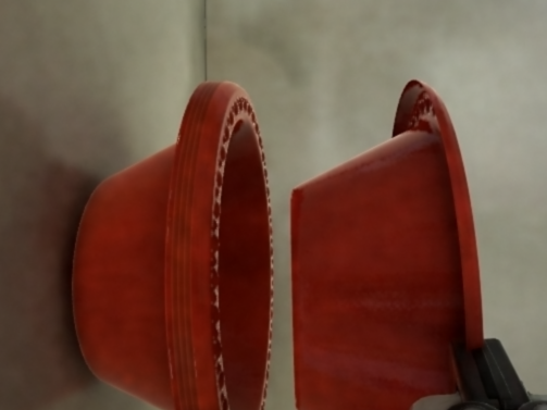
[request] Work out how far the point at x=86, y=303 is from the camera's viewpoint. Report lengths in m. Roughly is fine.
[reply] Roughly 0.22m
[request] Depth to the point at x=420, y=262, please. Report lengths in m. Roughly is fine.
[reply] Roughly 0.17m
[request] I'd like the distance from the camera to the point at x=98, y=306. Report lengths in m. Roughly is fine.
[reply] Roughly 0.22m
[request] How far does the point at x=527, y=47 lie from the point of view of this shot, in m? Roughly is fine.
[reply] Roughly 0.44m
